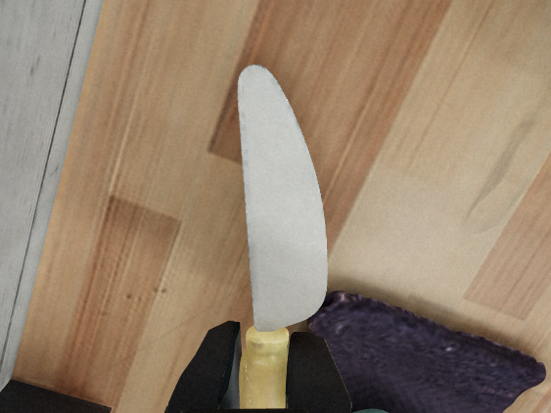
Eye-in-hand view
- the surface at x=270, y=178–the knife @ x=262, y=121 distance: 0.6 inches.
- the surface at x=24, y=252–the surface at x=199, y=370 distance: 3.5 inches.
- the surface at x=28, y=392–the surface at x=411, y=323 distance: 6.7 inches.
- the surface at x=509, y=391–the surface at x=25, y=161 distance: 8.1 inches.
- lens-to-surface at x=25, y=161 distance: 6.0 inches.
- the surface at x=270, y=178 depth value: 5.4 inches.
